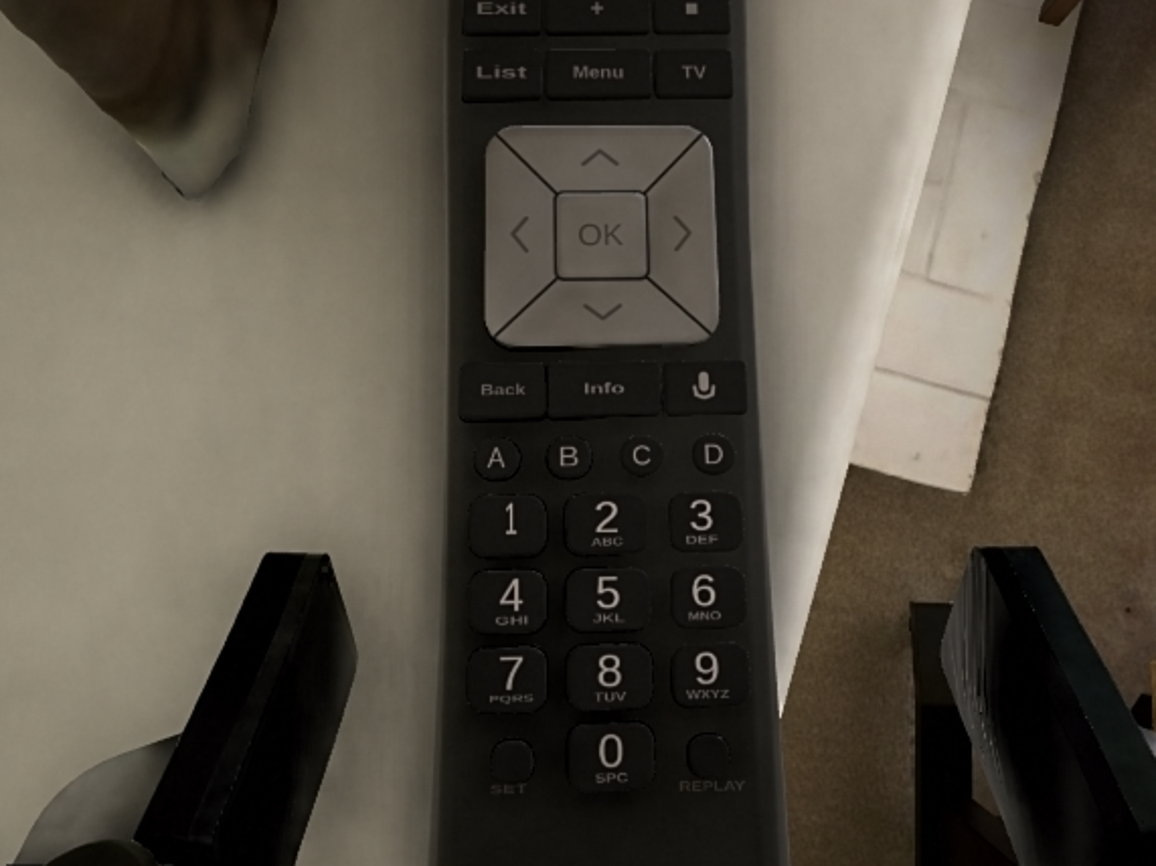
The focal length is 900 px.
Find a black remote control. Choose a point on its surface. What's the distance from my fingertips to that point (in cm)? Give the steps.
Where the fingertips would meet: at (645, 544), depth ≈ 12.2 cm
Black remote control: at (567, 61), depth ≈ 13.1 cm
Forward = object depth − fingertip depth = 13.1 − 12.2 = 0.9 cm
Right of the fingertips ≈ -1.1 cm
Down from the fingertips ≈ -6.9 cm
Distance = √(forward² + right² + down²) = √(0.9² + (-1.1)² + (-6.9)²) = 7.0 cm
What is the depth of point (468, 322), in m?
0.126
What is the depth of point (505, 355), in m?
0.125
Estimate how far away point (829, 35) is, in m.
0.160
